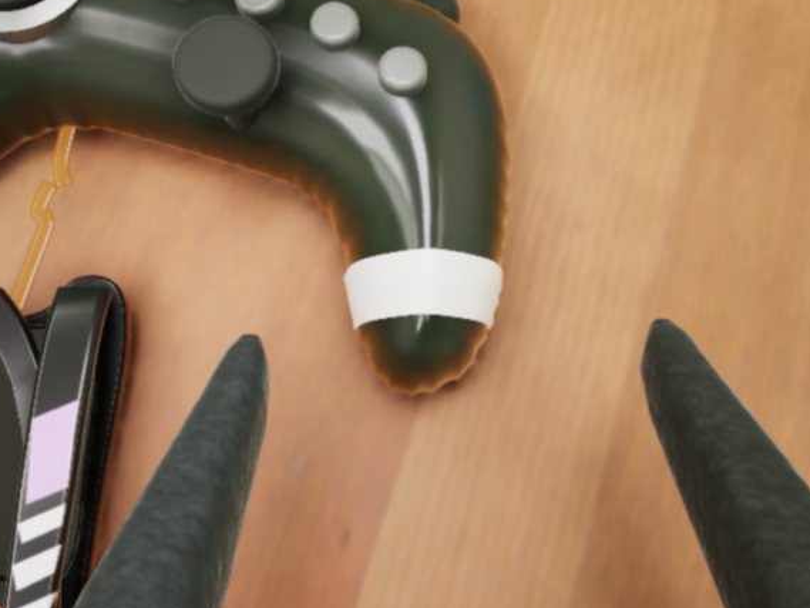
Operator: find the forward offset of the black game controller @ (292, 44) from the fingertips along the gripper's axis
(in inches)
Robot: about 2.6 in
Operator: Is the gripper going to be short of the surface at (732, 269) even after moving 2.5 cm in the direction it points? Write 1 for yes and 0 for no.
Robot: 1
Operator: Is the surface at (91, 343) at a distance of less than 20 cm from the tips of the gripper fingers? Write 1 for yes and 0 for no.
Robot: 1
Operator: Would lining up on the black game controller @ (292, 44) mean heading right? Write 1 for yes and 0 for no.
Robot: 0
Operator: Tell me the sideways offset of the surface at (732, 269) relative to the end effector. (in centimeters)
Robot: 7.3 cm right
